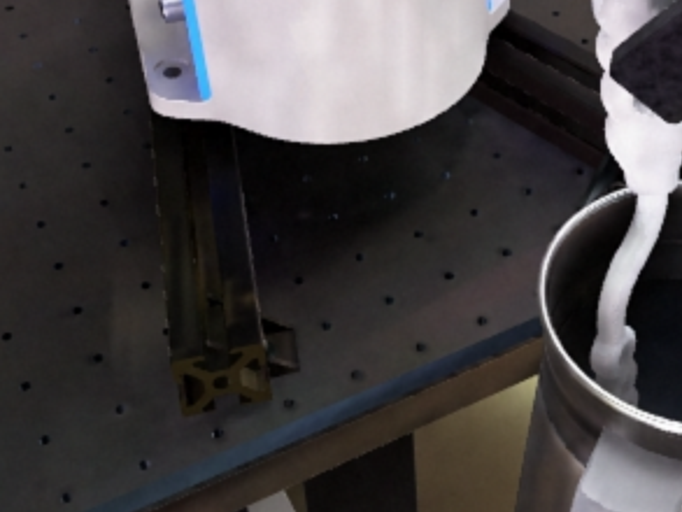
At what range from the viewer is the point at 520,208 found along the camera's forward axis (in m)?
0.60

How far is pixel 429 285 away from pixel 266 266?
76mm

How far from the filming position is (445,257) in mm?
587

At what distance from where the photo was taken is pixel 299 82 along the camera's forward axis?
556 mm

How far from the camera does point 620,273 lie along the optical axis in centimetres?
32.6

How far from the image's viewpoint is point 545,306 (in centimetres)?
31.1

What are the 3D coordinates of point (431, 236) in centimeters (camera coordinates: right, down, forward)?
(4.3, -0.9, 59.7)

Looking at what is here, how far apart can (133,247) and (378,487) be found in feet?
1.01

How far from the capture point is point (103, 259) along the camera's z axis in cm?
60.2

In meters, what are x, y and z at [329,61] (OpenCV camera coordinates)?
(-0.005, -0.085, 0.548)

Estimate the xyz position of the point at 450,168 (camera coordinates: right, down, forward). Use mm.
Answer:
(55, -44, 629)

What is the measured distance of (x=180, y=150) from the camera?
0.60m

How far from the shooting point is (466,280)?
0.57 m

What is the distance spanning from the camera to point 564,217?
1.964 ft

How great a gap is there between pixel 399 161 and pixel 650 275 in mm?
286
